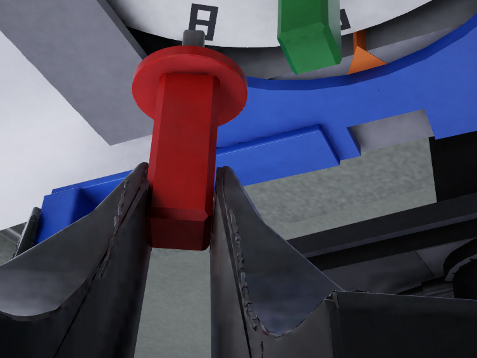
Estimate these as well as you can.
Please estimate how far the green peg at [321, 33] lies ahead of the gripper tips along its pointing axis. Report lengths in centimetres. Still 4.0 centimetres.
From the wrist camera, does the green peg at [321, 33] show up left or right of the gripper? That's right.
